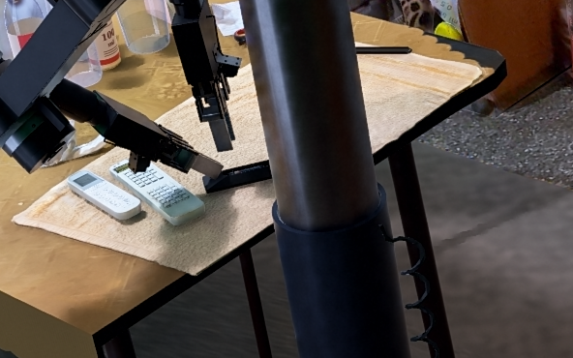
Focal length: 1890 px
(1) How far is the white air conditioner remote @ 104,193 from where the picture was taken, in meters? Answer in a sentence.
Solution: The white air conditioner remote @ 104,193 is at a depth of 2.76 meters.
(2) Estimate the distance between the camera and the long black slab @ 224,177. [meters] Answer in a sentence.
Solution: Along the camera's viewing axis, the long black slab @ 224,177 is 2.74 meters out.
(3) the depth at the clear jar @ 147,34, in meters? Answer in a sentence.
Solution: In this image, the depth of the clear jar @ 147,34 is roughly 3.16 meters.
